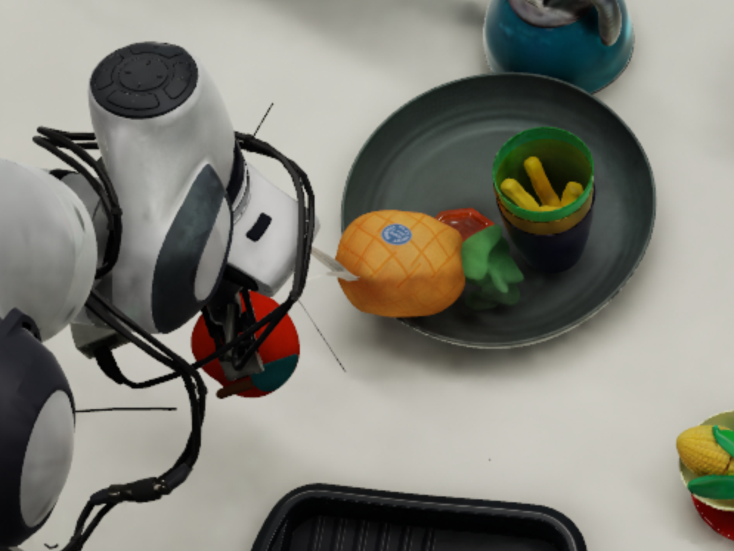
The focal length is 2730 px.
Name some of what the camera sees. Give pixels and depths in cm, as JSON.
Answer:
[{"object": "dark blue cup", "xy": [570, 241], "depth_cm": 209.2}, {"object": "blue kettle", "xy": [597, 34], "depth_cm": 219.8}, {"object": "orange plush pineapple", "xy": [426, 269], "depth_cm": 206.3}]

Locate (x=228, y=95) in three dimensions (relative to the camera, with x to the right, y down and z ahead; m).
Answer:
(-0.116, -0.151, 2.283)

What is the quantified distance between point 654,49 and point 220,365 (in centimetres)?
49.7

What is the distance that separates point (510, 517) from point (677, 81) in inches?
16.59

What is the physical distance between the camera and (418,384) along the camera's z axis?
6.977ft

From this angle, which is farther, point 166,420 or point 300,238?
point 166,420

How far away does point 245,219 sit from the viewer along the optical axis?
5.976 feet

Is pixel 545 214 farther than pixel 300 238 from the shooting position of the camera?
Yes

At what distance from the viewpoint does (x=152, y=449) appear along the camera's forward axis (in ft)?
6.986

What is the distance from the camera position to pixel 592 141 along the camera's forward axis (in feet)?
7.221

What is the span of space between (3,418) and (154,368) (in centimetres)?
85.5

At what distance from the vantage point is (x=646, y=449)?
2.074 m

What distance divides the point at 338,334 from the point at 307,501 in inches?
6.31

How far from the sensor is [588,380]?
83.03 inches

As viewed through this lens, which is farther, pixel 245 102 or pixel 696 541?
pixel 245 102

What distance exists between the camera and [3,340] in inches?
52.96

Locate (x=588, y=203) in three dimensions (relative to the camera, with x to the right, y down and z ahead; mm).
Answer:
(168, -55, 2072)

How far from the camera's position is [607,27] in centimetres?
218.2
